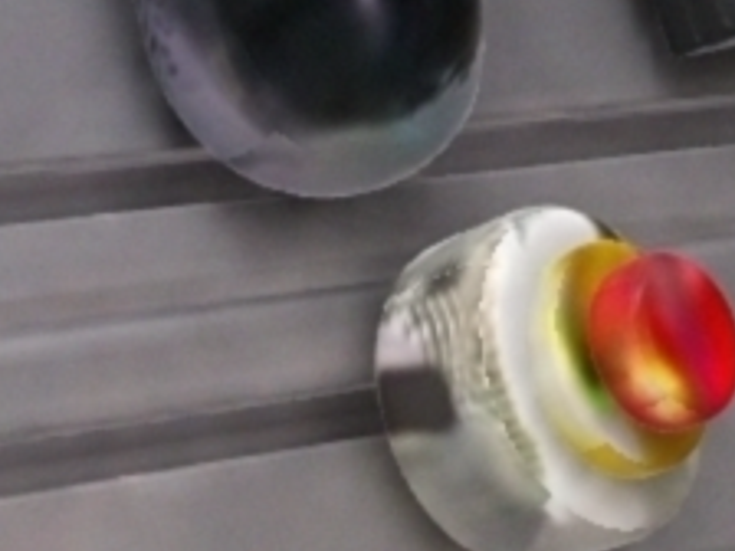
Please tell me the depth of the emergency stop button seen at 533,368 as seen from the camera. In millimeters, please. Leave out the unit.
Answer:
687
I'd like the distance from the camera to the surface at 365,542. In millimeters, please. Leave out the unit.
Answer:
694
need distance the computer mouse seen at 346,80 to the surface at 523,47
In millimeters, please. Leave out the unit.
Answer:
78
How far apart, point to point, are the surface at 287,382 and the emergency stop button seen at 533,368? In millimeters, please. Leave out the unit.
Answer:
39
How far does the camera sit from the computer mouse seen at 346,80? In millimeters, please. Leave out the unit.
Answer:
681
Camera-to-surface at 523,47 range? In millimeters, please. Leave out the unit.
Answer:
753
How far is the surface at 365,490 from where the picture was taken? In millimeters, please. Leave out the unit.
Answer:
697
